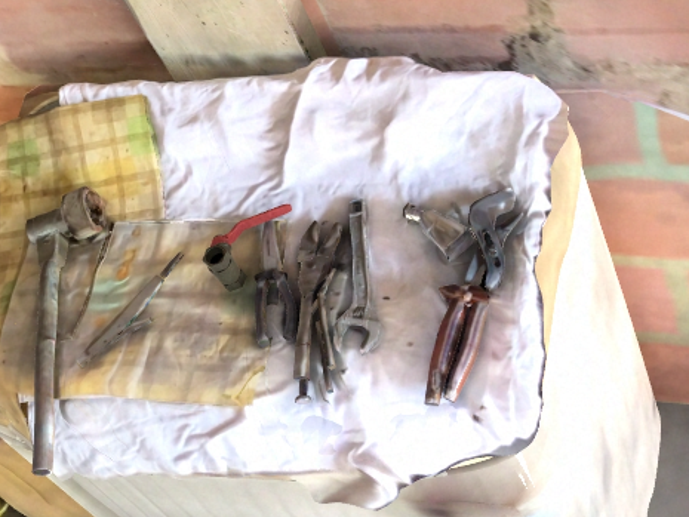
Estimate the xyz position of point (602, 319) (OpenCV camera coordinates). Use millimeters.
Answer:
(314, 74, 1774)

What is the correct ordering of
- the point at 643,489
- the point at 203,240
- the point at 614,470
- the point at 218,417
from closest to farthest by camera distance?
the point at 218,417 < the point at 203,240 < the point at 614,470 < the point at 643,489

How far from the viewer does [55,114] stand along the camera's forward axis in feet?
5.63

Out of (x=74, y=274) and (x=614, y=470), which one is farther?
(x=614, y=470)

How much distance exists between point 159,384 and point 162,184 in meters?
0.25

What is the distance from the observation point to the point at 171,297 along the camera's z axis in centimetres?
161.0

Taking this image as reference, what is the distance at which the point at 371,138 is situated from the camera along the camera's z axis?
1.59 m

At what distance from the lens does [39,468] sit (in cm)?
152.6

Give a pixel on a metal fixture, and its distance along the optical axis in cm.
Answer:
(449,228), 151.1 cm

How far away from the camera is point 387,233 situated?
1565 mm

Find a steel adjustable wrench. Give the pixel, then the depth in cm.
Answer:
(360, 304), 151.7 cm

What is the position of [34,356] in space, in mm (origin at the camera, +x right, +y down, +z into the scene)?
(-344, 109, 1621)

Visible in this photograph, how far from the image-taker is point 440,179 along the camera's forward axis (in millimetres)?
1565

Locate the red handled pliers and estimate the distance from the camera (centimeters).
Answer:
(457, 310), 146.1 centimeters

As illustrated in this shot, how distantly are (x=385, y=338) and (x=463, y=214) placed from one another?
6.28 inches

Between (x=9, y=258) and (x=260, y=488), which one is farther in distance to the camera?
(x=9, y=258)

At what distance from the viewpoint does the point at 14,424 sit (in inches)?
64.75

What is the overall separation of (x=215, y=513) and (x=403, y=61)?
559mm

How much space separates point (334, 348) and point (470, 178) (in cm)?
23.5

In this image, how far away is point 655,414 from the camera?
7.013 feet

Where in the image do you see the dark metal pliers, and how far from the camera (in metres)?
[322,262], 1.556 metres
